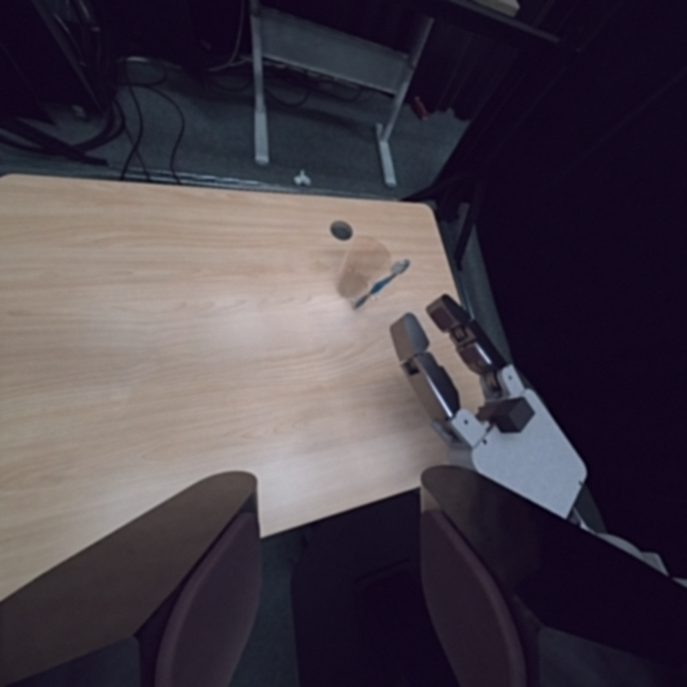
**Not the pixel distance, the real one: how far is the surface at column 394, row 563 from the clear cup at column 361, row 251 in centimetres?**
86.1 centimeters.

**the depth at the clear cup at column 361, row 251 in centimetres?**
44.1 centimeters.

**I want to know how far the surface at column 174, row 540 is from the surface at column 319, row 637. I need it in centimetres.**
91.2 centimeters.

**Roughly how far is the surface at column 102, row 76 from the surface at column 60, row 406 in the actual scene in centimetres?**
161.8 centimeters.

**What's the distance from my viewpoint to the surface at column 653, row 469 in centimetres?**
106.8 centimeters.

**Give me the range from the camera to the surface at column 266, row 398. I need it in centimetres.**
39.3 centimeters.

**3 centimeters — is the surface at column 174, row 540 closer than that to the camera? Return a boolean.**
False

